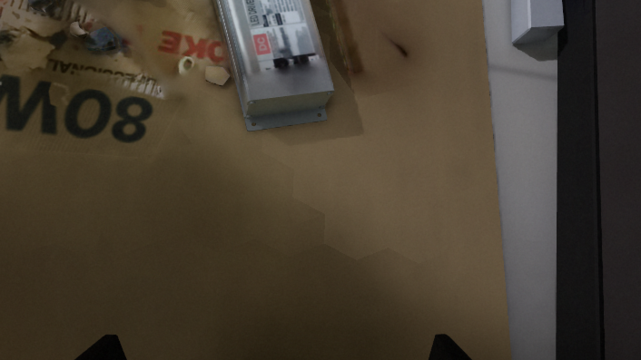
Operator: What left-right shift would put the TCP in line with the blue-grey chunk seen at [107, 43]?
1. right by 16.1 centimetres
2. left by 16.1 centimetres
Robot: 2
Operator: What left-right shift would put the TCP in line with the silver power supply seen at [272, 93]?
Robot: left by 1.8 centimetres
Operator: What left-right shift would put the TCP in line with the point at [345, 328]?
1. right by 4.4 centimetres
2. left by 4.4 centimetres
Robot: 1
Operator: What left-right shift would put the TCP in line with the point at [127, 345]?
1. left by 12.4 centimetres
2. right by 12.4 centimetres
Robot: 1
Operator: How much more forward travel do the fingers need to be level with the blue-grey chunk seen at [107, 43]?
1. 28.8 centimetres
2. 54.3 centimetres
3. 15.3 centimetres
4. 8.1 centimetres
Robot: 1
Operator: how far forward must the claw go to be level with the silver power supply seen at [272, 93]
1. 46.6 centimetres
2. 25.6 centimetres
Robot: 2
